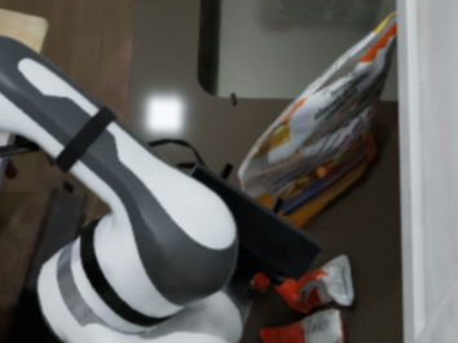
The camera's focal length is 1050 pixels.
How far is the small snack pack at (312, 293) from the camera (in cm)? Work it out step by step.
Actual size ≈ 8.9 cm
Edges: (288, 304), (351, 277)
Apparent size = sqrt((351 - 288)^2 + (304 - 277)^2) = 69 px
Depth = focal length * actual size / apparent size = 1050 * 8.9 / 69 = 135.4 cm
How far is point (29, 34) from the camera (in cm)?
162.1
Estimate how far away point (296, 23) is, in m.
1.76
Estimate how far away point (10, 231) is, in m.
2.39
